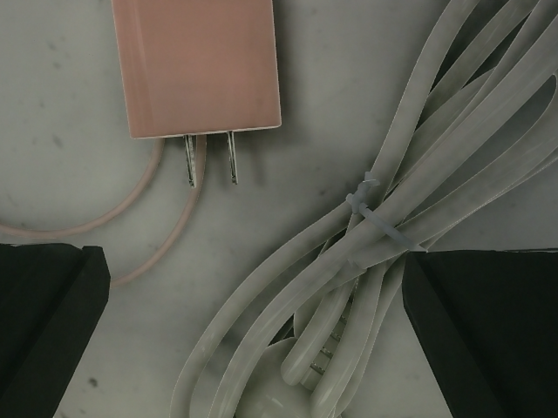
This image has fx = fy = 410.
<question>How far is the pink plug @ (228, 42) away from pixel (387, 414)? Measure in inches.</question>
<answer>5.3</answer>
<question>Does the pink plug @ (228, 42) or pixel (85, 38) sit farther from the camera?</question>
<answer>pixel (85, 38)</answer>
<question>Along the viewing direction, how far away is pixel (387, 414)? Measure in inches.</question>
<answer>5.9</answer>
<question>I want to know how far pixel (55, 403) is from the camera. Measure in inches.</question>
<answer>2.7</answer>
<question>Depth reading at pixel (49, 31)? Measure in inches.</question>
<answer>5.4</answer>
